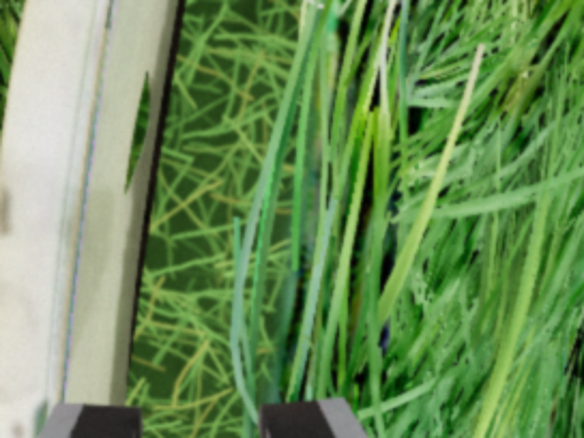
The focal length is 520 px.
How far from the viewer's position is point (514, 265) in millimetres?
343

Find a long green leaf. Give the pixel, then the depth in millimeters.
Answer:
(400, 273), 342 millimeters

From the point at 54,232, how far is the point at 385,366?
0.275 meters

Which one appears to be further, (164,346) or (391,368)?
(391,368)

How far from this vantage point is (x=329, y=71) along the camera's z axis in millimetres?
322

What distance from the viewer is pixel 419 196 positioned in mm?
343

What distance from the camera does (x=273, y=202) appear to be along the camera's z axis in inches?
10.13

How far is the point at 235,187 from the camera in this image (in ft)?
1.059

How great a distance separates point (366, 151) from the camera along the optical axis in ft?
1.007

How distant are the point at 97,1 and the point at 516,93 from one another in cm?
31.1

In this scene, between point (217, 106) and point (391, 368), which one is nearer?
point (217, 106)

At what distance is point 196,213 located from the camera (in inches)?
12.76

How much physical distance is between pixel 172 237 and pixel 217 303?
52 millimetres

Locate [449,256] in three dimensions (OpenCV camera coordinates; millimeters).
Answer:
(111, 27, 353)

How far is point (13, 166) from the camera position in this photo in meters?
0.128

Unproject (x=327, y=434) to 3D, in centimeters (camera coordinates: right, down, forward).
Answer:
(0.6, 3.2, 7.3)
